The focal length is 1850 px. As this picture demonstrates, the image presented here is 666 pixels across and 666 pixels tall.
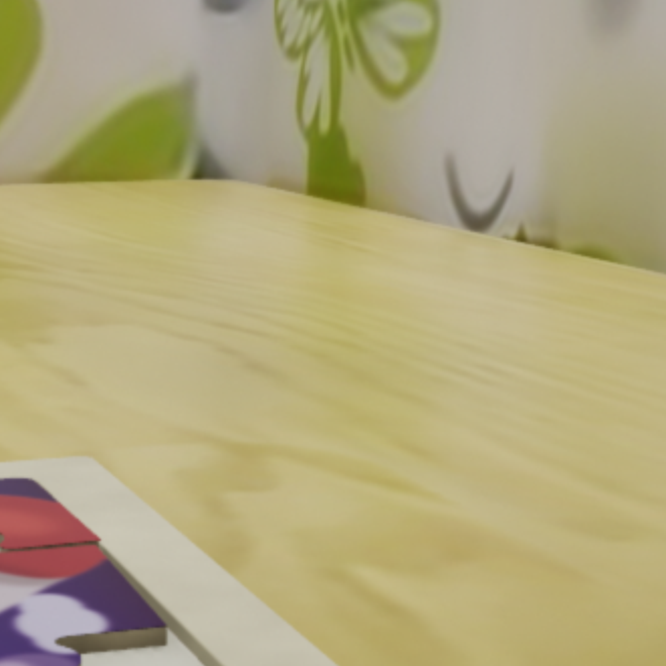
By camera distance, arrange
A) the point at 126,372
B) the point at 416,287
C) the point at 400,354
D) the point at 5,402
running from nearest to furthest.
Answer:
the point at 5,402, the point at 126,372, the point at 400,354, the point at 416,287

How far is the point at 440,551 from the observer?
21.7 centimetres

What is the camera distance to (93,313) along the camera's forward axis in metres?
0.390

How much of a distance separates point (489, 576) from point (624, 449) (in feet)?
0.228

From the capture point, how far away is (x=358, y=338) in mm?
364

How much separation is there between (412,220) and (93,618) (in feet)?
1.348

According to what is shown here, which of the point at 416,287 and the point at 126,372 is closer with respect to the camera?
the point at 126,372

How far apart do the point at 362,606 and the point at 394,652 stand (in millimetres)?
15

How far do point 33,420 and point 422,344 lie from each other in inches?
3.85

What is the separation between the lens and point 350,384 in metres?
0.317

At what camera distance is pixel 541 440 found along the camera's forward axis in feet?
0.906

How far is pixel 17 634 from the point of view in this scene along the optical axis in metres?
0.171

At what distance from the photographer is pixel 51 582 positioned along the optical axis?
0.187 metres

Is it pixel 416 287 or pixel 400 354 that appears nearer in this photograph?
pixel 400 354

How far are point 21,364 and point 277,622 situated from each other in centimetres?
16.6

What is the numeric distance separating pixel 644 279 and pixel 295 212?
174 mm

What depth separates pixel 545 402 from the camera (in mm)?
304

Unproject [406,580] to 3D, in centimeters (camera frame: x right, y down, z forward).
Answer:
(0.8, 2.8, 20.6)

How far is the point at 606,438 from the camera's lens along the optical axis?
0.278 meters

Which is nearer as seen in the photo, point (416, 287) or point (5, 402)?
point (5, 402)

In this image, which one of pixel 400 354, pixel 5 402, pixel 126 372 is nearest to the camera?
pixel 5 402

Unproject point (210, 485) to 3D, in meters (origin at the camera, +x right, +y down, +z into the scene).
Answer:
(-0.016, 0.020, 0.247)

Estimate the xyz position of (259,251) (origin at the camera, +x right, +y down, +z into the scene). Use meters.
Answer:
(-0.020, -0.022, 0.500)
